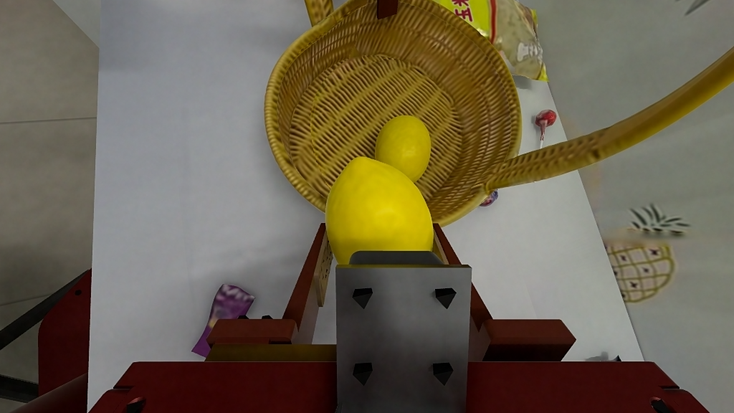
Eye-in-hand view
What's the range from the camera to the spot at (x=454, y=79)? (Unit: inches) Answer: I'd say 12.3 inches.
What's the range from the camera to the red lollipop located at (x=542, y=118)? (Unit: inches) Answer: I'd say 13.7 inches.
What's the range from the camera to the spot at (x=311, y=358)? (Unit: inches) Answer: I'd say 2.7 inches.
